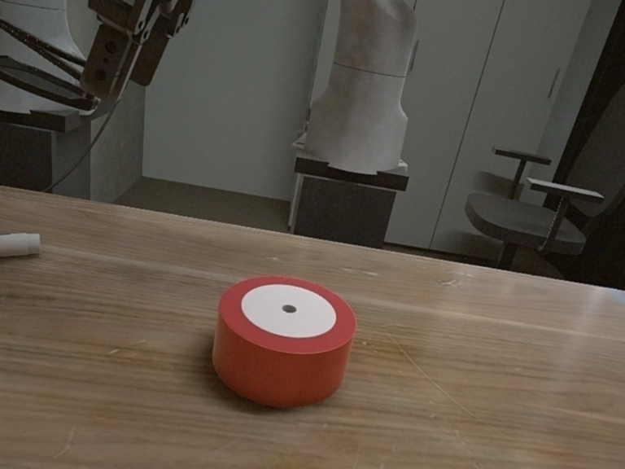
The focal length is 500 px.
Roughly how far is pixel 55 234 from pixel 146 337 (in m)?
0.166

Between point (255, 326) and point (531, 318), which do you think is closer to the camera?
point (255, 326)

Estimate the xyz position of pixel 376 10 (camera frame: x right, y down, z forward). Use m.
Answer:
(0.084, -0.296, 0.656)

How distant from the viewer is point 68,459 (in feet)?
0.750

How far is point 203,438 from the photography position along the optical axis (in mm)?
254

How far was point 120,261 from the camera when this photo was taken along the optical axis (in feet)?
1.315

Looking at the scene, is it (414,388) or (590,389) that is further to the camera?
(590,389)

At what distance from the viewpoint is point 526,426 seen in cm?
30.8

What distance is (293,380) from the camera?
10.86 inches

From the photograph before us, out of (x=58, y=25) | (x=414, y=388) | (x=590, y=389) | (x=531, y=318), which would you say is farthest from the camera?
(x=58, y=25)

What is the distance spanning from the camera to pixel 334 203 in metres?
0.744

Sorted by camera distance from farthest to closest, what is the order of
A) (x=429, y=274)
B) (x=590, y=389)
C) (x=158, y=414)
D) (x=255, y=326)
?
(x=429, y=274), (x=590, y=389), (x=255, y=326), (x=158, y=414)

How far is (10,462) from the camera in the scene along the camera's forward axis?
0.222 meters

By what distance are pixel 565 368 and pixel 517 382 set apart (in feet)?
0.181

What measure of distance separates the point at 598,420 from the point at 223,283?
0.923ft

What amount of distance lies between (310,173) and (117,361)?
0.484 m

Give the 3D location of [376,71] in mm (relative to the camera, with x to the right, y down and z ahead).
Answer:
(88, -225, 685)

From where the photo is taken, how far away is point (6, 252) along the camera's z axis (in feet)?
1.215

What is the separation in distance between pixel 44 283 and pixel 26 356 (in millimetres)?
82

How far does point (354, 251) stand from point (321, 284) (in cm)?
8.9

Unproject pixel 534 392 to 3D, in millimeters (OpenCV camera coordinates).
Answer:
(152, 108, 340)

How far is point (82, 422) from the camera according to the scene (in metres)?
0.249

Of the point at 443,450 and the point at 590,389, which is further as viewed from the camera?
the point at 590,389
